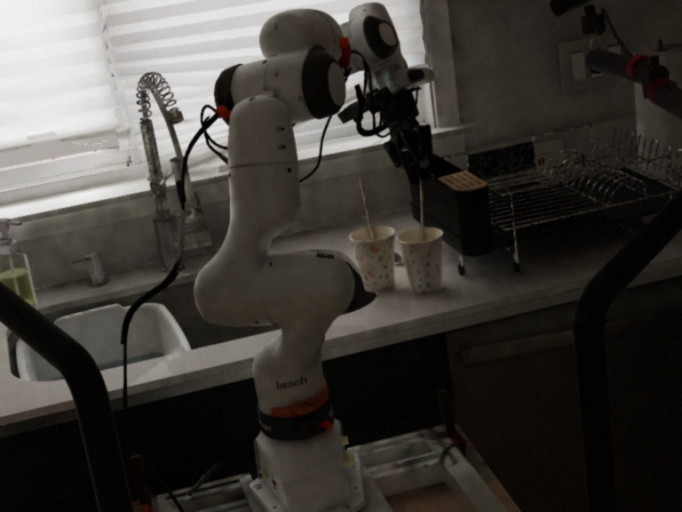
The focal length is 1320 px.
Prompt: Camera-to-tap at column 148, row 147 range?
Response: 9.0 feet.

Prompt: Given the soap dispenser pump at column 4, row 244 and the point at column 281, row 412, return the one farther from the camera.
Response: The soap dispenser pump at column 4, row 244.

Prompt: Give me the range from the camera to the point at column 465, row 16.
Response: 9.6 feet.

